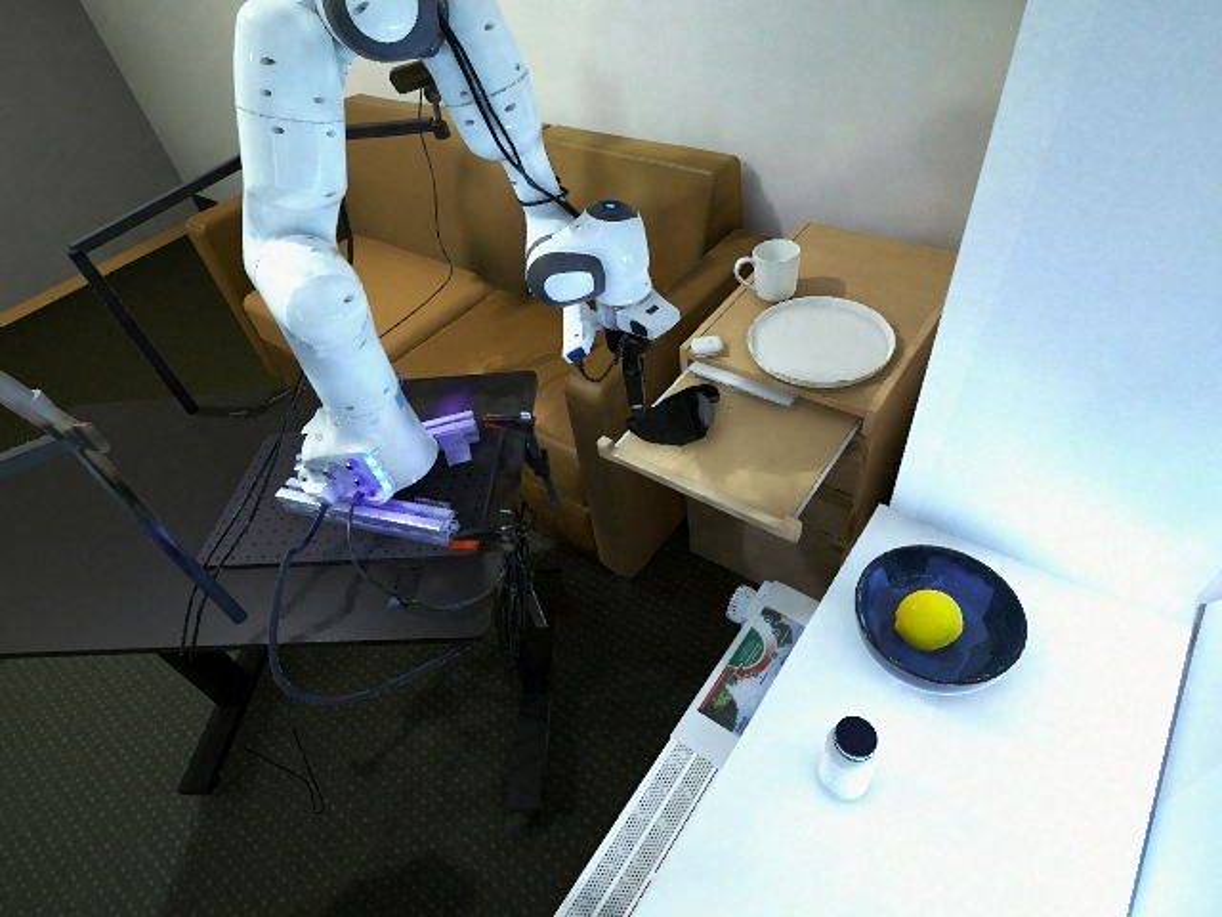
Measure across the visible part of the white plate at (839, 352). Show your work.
Real span ≈ 26.5 cm
Opposite edges: (748, 341), (895, 341)
Span in the image = 895 - 748 = 147 px
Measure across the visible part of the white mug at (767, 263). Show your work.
Real span ≈ 12.4 cm
Opposite edges: (767, 240), (767, 301)
Span in the image = 301 - 240 = 61 px
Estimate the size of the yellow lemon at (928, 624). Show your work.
Real span ≈ 6.8 cm
Opposite edges: (928, 590), (928, 651)
Span in the image = 651 - 590 = 61 px
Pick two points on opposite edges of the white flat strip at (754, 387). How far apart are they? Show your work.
Real span ≈ 21.1 cm
Opposite edges: (689, 365), (792, 401)
Span in the image = sqrt((792 - 689)^2 + (401 - 365)^2) = 109 px
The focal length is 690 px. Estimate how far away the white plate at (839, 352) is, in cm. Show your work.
Depth = focal length * real span / span in the image = 690 * 26.5 / 147 = 124.4 cm
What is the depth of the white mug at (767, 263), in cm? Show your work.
Depth = focal length * real span / span in the image = 690 * 12.4 / 61 = 140.3 cm
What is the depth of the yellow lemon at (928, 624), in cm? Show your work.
Depth = focal length * real span / span in the image = 690 * 6.8 / 61 = 76.9 cm
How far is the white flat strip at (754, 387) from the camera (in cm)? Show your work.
Depth = focal length * real span / span in the image = 690 * 21.1 / 109 = 133.6 cm
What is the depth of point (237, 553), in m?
1.093
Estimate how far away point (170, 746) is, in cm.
169.9
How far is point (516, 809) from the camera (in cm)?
141.6
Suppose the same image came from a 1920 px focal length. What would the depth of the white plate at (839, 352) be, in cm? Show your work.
Depth = focal length * real span / span in the image = 1920 * 26.5 / 147 = 346.1 cm
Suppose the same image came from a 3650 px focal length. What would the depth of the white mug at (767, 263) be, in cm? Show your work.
Depth = focal length * real span / span in the image = 3650 * 12.4 / 61 = 742.0 cm
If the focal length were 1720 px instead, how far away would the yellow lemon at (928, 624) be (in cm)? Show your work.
Depth = focal length * real span / span in the image = 1720 * 6.8 / 61 = 191.7 cm
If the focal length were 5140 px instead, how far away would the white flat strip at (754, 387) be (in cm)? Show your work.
Depth = focal length * real span / span in the image = 5140 * 21.1 / 109 = 995.0 cm
